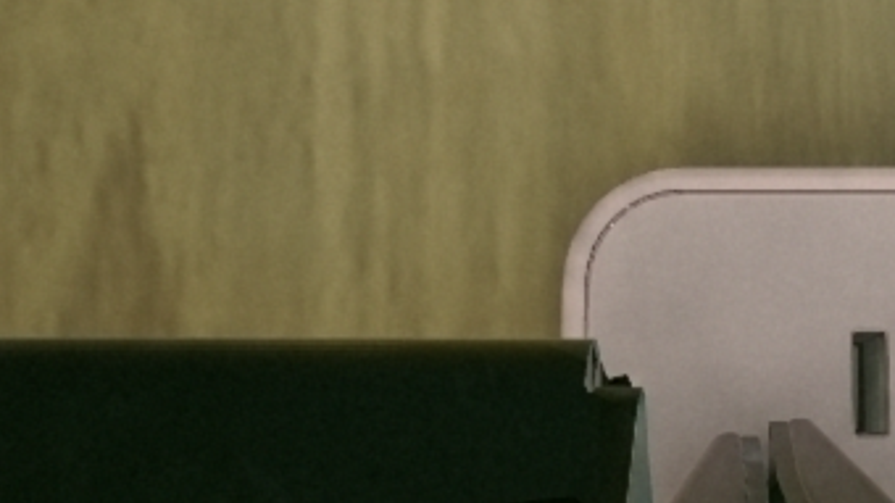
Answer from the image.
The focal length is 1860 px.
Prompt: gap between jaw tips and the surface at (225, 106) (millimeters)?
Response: around 65mm

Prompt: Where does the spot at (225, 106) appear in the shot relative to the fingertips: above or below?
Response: above

